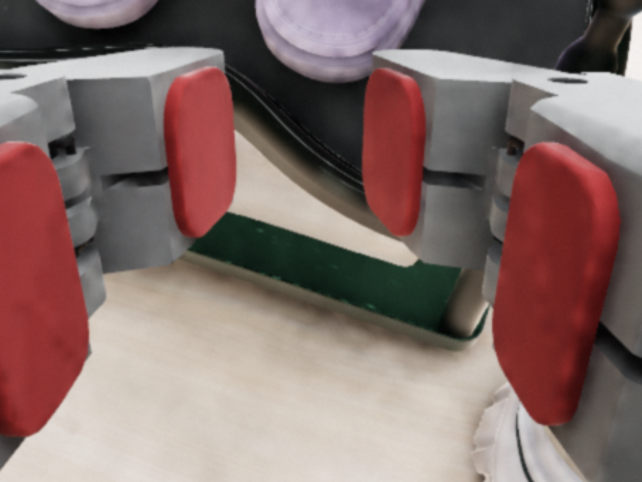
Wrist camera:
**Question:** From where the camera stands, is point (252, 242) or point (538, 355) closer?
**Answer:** Point (538, 355).

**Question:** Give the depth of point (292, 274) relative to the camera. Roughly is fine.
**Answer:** 0.29 m.

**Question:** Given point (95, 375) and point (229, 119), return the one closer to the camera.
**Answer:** Point (229, 119).

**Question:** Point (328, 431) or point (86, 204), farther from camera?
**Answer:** Point (328, 431).

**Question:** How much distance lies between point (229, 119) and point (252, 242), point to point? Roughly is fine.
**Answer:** 0.17 m.

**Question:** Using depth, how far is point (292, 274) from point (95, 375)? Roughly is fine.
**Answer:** 0.10 m.

